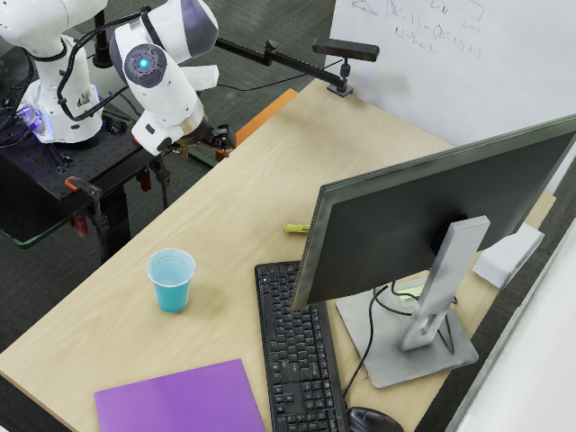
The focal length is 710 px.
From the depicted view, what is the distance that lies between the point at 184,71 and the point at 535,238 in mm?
894

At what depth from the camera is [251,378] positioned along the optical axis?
1.392m

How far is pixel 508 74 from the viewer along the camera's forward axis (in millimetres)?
1720

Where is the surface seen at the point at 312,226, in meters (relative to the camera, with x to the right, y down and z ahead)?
(0.039, 0.016, 1.103)

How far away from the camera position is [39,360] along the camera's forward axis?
137.1 cm

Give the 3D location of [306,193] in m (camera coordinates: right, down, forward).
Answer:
(0.045, -0.054, 1.734)

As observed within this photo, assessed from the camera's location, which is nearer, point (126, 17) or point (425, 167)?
point (425, 167)

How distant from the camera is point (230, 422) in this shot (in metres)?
1.319

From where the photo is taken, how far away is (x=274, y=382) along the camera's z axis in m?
1.369

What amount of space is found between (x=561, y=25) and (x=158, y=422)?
1.198 m

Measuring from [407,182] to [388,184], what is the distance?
38mm

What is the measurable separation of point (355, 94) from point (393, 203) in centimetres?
97.4

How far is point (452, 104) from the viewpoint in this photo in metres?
1.870

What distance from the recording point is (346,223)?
110.9 cm

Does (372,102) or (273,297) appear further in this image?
(372,102)

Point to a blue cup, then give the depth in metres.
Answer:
(168,264), 1.457 metres

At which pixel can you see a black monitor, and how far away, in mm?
(354,247), 1168 mm

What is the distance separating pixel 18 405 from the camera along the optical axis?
210.1 centimetres

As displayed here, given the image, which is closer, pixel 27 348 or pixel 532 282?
pixel 27 348
